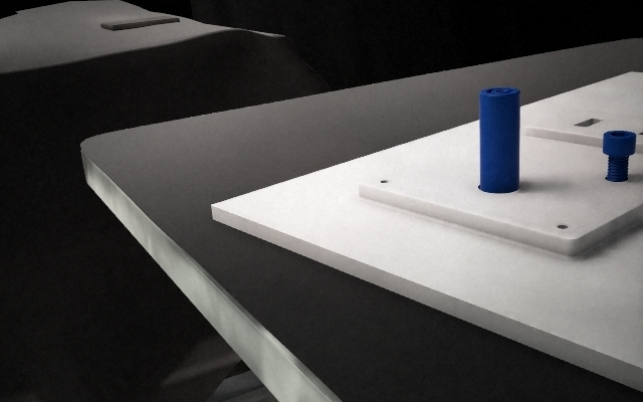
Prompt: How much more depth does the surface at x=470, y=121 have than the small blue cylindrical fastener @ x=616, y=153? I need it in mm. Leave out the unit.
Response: 188

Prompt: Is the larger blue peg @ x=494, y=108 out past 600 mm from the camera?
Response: no

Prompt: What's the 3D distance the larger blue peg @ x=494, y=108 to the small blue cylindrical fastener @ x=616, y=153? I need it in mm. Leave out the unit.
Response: 55

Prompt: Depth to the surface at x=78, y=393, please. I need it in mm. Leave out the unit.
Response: 1221

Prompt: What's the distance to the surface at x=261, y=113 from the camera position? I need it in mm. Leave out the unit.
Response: 570

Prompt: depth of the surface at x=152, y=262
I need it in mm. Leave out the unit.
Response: 1242

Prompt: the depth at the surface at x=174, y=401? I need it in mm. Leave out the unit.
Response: 1304

